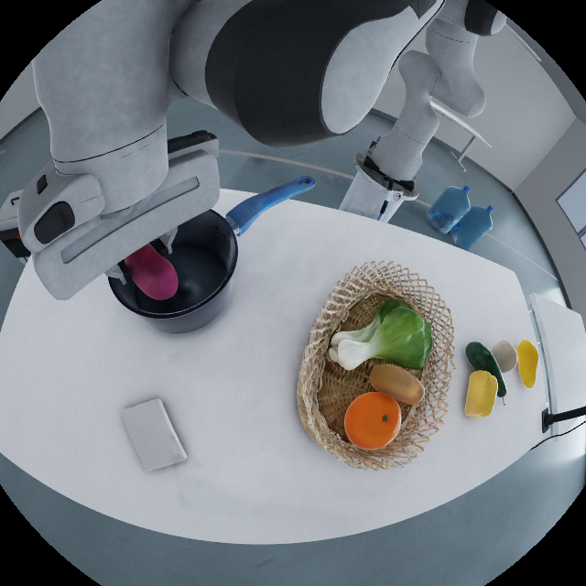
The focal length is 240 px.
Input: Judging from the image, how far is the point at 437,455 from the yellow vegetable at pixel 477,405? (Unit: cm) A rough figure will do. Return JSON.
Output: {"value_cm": 12}
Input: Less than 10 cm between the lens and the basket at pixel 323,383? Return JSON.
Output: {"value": false}
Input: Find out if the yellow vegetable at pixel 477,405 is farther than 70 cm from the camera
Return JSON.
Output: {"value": false}
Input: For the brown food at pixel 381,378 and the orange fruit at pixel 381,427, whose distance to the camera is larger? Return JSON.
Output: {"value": "brown food"}
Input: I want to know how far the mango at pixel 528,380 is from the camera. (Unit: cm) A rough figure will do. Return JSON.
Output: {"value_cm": 38}
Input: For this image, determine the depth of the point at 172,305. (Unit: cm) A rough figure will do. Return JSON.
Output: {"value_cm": 32}
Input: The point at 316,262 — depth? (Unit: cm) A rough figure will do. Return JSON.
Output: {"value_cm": 41}
